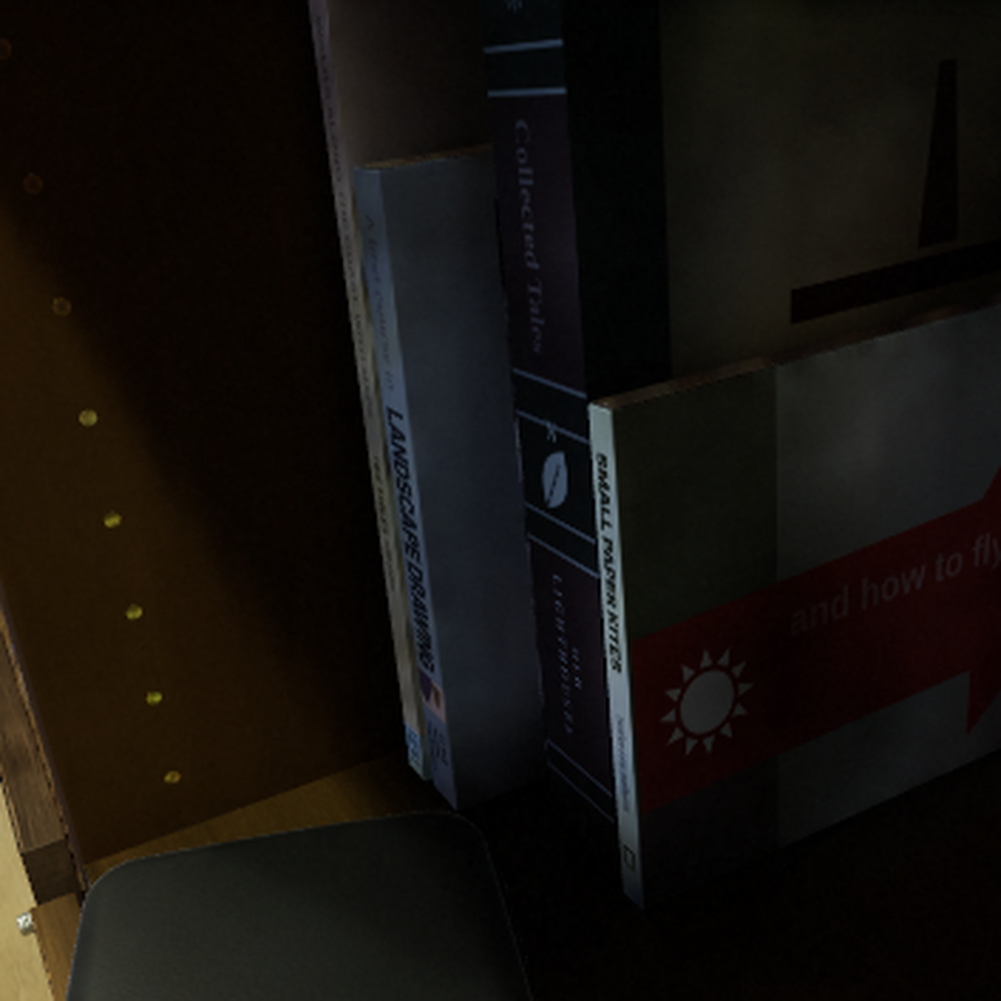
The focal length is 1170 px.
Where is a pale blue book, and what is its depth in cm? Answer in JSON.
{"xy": [463, 423], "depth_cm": 34.4}
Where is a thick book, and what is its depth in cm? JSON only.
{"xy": [900, 140], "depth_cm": 31.1}
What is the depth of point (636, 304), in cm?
29.2
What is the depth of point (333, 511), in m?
0.38
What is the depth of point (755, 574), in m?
0.32
